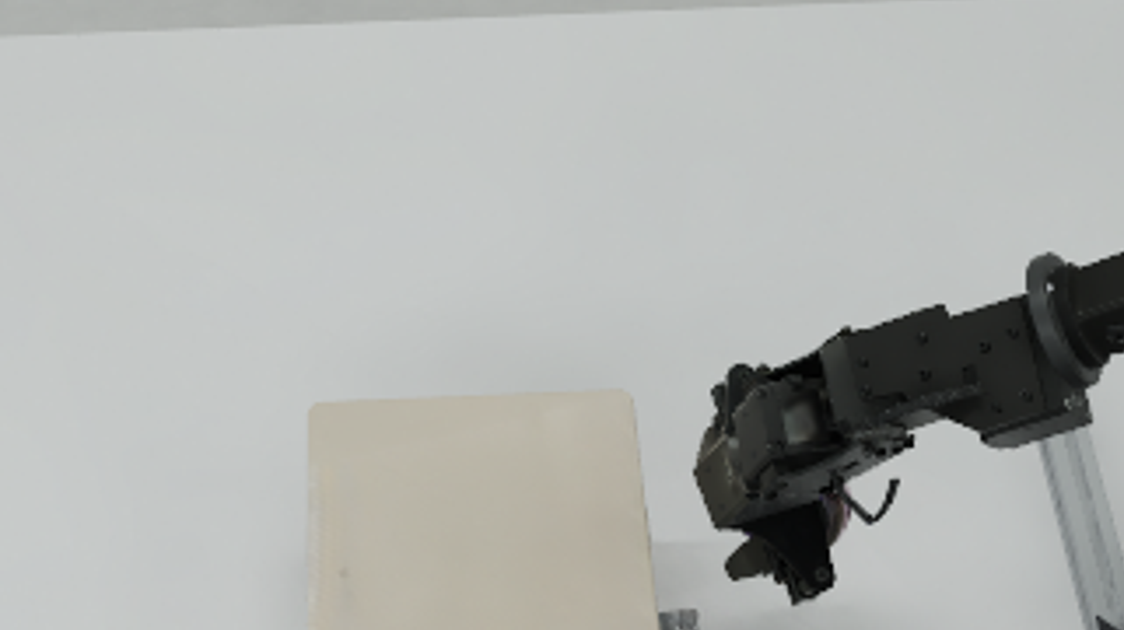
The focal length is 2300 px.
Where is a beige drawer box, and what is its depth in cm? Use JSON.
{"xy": [470, 526], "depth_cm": 101.7}
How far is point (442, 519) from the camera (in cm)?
102.0
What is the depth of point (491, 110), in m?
1.314
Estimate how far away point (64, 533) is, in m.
1.156
